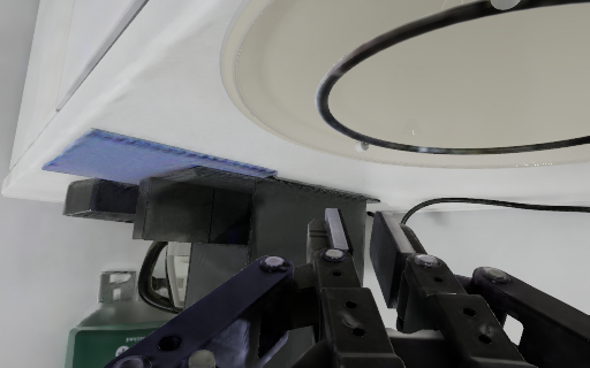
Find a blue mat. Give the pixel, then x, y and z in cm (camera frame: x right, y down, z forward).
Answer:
[111, 159], at (-19.3, -2.6, 41.3)

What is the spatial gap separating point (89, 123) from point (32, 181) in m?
0.45

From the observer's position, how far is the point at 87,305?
1.00 m

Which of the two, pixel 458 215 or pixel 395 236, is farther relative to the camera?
pixel 458 215

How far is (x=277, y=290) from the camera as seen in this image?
10.6 centimetres

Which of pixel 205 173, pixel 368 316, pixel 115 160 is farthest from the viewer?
pixel 205 173

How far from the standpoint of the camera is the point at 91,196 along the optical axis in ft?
1.86

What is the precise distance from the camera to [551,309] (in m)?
0.10

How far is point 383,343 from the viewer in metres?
0.08

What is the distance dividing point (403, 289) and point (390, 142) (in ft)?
0.53

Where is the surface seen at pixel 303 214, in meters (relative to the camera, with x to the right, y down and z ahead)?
(0.011, 0.039, 0.503)

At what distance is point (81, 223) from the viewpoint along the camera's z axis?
1008mm

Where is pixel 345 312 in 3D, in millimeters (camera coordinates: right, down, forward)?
(11, 28, 87)

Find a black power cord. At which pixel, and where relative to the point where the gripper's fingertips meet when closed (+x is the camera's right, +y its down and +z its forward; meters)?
[418,206], offset (0.159, 0.013, 0.421)

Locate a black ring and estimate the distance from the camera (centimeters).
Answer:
[382,43], 13.9 centimeters

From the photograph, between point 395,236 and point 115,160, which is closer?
point 395,236

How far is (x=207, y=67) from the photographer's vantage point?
0.20 meters

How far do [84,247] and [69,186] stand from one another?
1.482 feet

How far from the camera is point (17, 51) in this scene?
0.95 metres

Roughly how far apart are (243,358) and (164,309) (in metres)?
0.85
